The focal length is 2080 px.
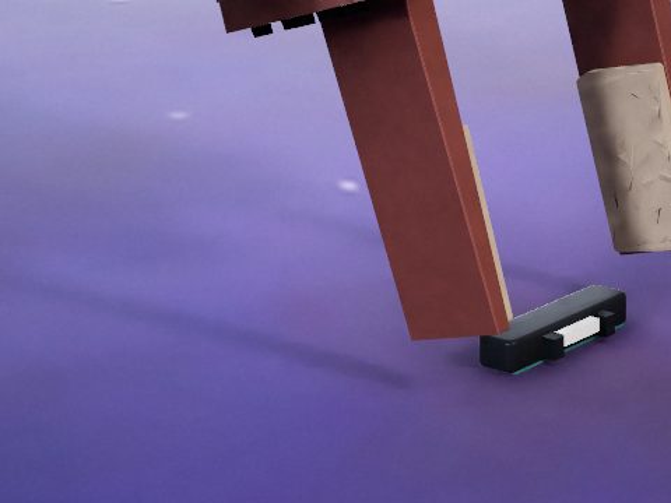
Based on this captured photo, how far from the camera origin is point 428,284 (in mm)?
399

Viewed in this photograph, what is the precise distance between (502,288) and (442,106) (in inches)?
1.45

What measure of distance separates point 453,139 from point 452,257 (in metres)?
0.023

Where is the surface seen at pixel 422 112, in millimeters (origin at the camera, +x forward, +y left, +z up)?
(386, -16, 26)

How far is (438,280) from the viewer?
39.6 centimetres

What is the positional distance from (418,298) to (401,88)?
0.138ft

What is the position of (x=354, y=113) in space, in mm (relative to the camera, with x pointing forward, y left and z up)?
(398, -4, 26)

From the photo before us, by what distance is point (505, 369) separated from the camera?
0.413 meters

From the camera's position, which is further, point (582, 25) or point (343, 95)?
point (582, 25)

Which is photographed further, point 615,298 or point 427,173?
point 615,298

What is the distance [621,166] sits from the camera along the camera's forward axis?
1.454 ft

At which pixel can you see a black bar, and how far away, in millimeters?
(601,315), 428 millimeters

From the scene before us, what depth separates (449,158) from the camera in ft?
1.262

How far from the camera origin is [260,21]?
1.251 feet

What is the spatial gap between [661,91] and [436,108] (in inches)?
2.71

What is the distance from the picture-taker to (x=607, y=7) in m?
0.438

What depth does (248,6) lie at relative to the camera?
1.256ft
